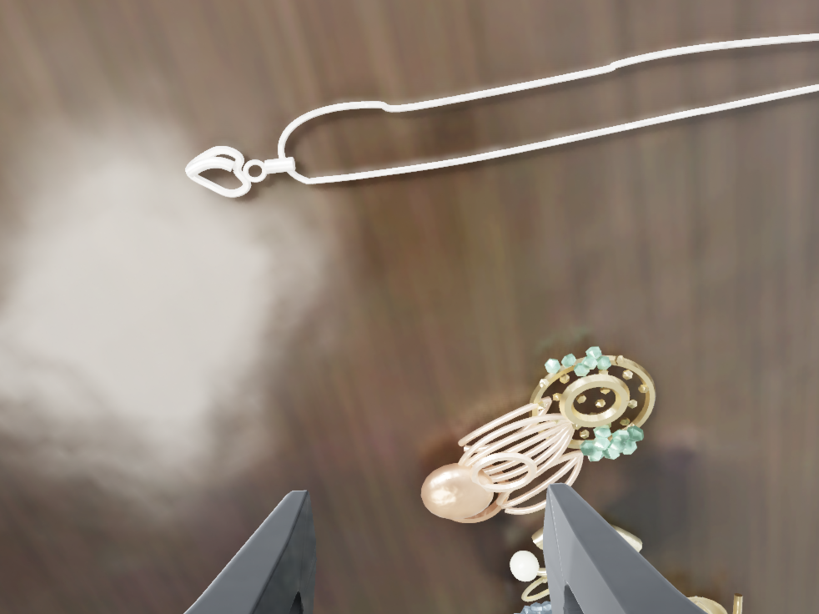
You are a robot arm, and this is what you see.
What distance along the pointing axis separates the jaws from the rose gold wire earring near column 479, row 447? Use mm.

42 mm

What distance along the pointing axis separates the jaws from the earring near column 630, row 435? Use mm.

43 mm

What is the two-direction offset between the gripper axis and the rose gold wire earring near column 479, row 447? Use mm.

13 mm right, 22 mm down

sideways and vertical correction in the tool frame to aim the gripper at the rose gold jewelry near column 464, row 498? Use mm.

10 mm right, 34 mm down

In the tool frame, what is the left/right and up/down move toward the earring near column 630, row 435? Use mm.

49 mm right, 20 mm down

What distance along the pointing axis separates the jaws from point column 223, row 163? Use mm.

47 mm

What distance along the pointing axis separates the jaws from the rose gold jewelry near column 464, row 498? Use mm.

38 mm

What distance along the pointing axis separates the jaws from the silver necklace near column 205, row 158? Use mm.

48 mm

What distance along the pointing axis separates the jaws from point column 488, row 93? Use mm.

50 mm

